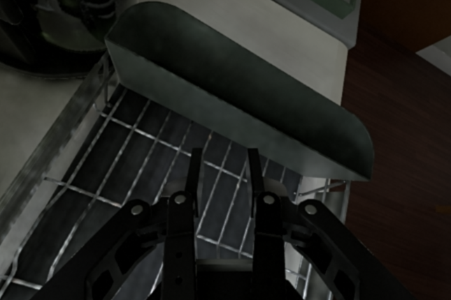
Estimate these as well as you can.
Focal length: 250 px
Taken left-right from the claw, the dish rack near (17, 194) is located 7 in left.
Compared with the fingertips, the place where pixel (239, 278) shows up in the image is lower.
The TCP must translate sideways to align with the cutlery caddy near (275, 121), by 3 in right.
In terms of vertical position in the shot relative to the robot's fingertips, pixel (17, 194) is further down.
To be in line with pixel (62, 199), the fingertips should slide 7 in left.
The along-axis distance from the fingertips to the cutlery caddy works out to 7 in.
